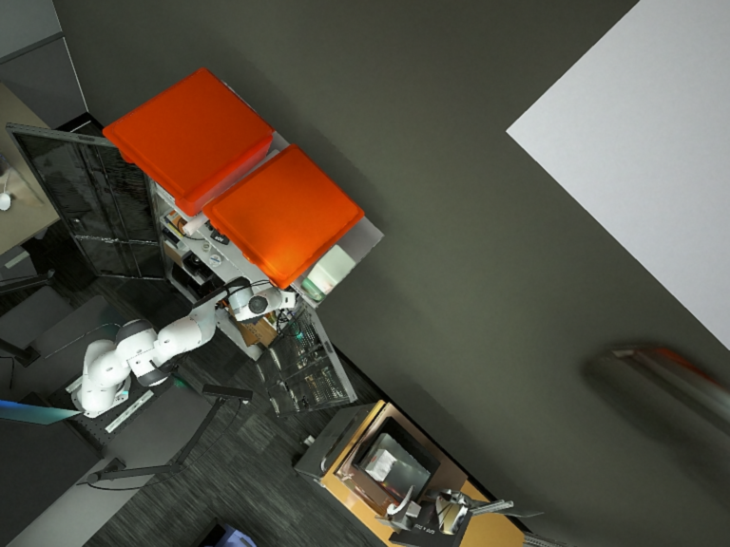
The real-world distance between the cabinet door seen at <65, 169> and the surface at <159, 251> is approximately 0.8 m.
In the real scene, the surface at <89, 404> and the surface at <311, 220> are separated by 1.0 m, point to point.
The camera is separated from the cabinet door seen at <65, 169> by 1.8 m.
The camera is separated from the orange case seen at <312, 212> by 1.6 m.
